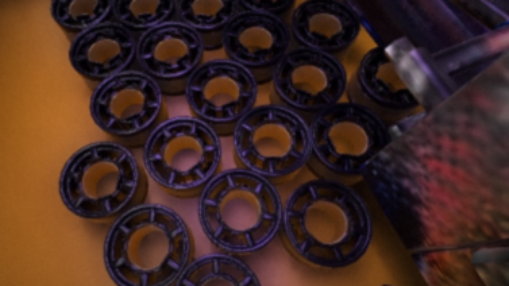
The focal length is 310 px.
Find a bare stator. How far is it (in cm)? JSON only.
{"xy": [114, 37], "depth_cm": 12.2}
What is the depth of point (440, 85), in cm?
7.0
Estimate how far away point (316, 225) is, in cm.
10.5
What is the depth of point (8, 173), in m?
0.117
